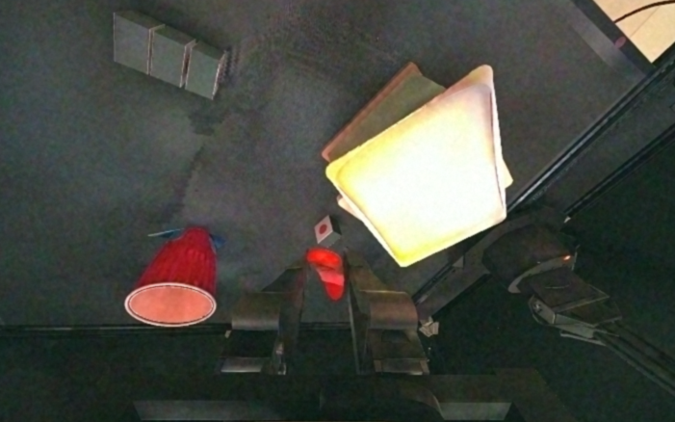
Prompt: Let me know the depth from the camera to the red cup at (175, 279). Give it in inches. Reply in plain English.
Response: In this image, the depth of the red cup at (175, 279) is roughly 11.1 in.

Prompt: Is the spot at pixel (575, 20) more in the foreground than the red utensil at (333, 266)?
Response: No

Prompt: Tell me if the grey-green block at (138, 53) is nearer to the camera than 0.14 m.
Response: No

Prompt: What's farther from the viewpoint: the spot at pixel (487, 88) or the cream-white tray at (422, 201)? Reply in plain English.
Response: From the camera's viewpoint, the farther of the spot at pixel (487, 88) and the cream-white tray at (422, 201) is the cream-white tray at (422, 201).

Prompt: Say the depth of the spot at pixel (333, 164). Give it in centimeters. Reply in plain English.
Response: The estimated depth of the spot at pixel (333, 164) from the camera is 19.9 cm.

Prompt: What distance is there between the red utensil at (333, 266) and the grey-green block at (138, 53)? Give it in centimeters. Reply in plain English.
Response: The vector from the red utensil at (333, 266) to the grey-green block at (138, 53) has a length of 22.8 cm.

